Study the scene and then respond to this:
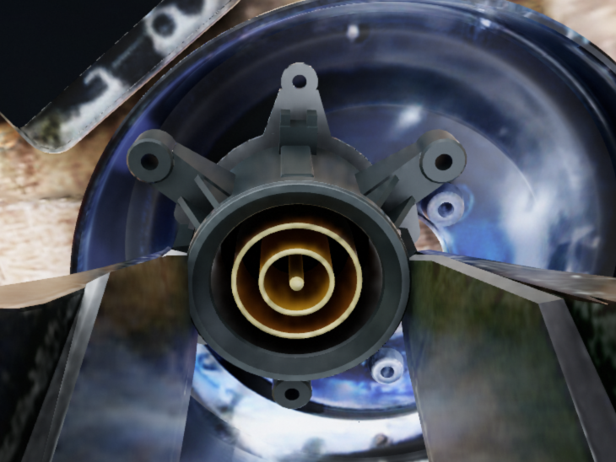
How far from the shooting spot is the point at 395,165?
0.346 feet

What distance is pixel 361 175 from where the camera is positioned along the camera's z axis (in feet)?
0.367

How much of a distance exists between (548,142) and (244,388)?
0.113 metres

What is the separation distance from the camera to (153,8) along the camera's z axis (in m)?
0.147

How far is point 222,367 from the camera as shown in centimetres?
19.5

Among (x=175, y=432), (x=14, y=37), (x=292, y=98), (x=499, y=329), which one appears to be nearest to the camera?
(x=499, y=329)

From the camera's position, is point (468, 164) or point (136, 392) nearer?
point (136, 392)

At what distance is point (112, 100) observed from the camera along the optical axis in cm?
15.6

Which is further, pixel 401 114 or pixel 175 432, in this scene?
pixel 401 114

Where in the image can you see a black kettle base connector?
[315, 266]

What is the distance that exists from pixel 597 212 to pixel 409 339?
0.097 metres

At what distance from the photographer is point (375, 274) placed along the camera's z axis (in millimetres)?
112

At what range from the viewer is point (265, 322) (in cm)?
11.0

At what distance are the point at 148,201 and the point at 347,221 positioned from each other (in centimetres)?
7.7

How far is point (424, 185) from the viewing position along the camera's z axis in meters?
0.105

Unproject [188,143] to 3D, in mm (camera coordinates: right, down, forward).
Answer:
(-31, -23, 167)

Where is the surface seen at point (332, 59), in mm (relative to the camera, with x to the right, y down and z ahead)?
(6, -43, 159)
